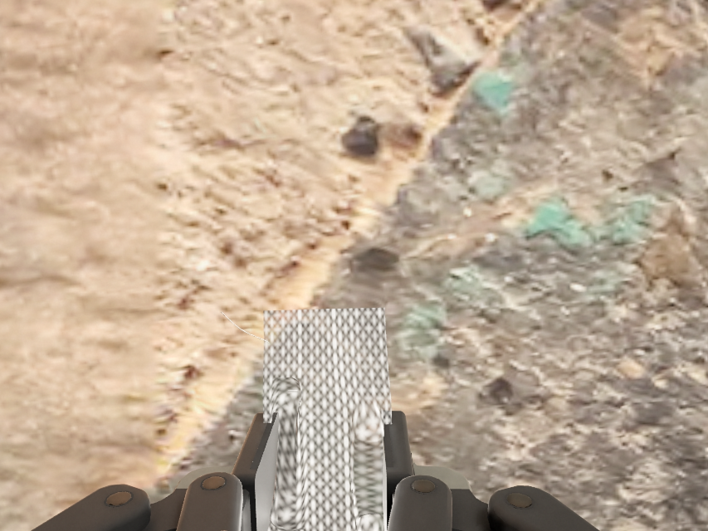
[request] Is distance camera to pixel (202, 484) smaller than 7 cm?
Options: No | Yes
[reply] No
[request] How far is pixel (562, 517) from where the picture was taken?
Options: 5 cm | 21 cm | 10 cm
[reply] 10 cm
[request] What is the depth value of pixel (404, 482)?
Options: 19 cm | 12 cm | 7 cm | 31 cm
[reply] 12 cm
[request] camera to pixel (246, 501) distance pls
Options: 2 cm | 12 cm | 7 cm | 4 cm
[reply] 12 cm
